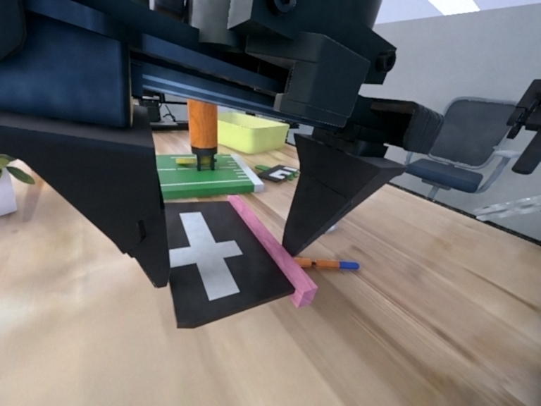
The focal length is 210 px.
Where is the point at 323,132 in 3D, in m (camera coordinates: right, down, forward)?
(0.028, -0.038, 0.111)

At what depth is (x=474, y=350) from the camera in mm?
163

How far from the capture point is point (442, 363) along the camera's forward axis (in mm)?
152

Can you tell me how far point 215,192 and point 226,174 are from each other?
5.8 centimetres

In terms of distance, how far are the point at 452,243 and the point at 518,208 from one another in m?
0.15

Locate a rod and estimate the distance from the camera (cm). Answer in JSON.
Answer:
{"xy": [332, 265], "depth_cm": 21.8}

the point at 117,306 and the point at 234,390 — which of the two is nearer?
the point at 234,390

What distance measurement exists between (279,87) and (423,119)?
7.2 cm

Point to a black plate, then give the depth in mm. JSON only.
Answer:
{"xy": [275, 172], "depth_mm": 437}

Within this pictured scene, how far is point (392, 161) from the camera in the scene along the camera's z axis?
0.10 metres

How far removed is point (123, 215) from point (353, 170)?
0.09m

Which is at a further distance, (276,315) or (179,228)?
(276,315)

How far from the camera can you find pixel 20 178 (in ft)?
0.69

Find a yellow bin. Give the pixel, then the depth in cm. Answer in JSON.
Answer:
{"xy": [253, 137], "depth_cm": 52.4}

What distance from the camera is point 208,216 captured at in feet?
0.49

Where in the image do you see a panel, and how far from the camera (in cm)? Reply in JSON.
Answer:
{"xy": [227, 283], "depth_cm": 10.0}

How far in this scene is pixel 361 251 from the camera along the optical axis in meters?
0.25

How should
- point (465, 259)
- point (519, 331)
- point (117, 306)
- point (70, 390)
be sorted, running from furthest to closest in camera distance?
point (465, 259), point (519, 331), point (117, 306), point (70, 390)

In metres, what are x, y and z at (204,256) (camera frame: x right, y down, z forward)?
(-0.036, 0.029, 0.112)

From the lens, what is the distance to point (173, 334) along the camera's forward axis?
0.15 meters

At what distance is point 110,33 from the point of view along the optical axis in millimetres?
36
